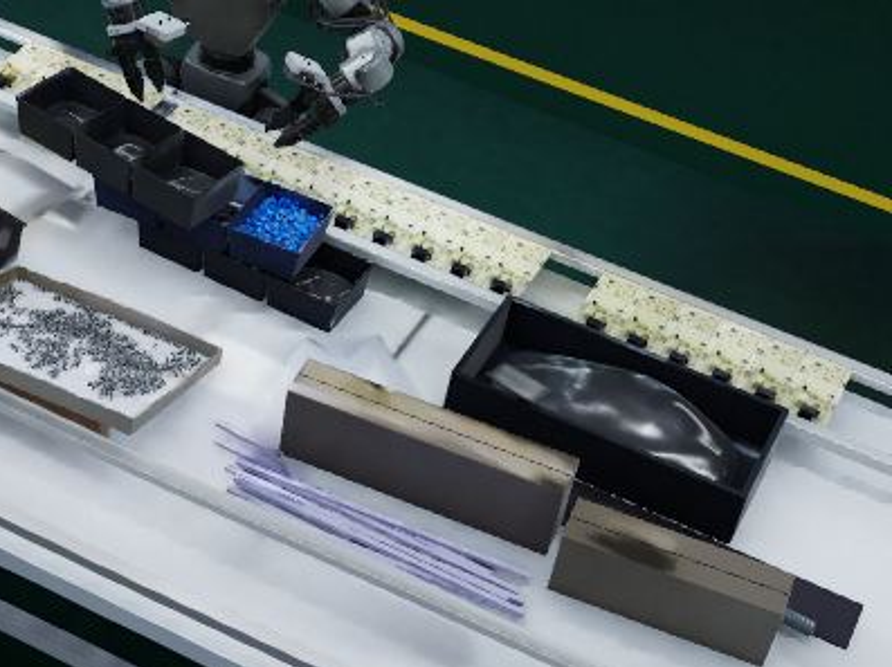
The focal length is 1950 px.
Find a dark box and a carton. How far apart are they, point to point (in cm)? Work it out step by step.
Dark box: at (619, 468), depth ≈ 264.2 cm
Carton: at (616, 558), depth ≈ 244.8 cm
Difference in the image plane ≈ 10.7 cm
Depth difference = 264.2 - 244.8 = 19.4 cm
Distance = √(difference in the image plane² + depth difference²) = √(10.7² + 19.4²) = 22.2 cm
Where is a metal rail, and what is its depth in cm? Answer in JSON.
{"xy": [589, 261], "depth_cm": 296.1}
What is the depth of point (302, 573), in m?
2.493
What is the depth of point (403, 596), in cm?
242.1
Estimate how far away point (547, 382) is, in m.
2.776
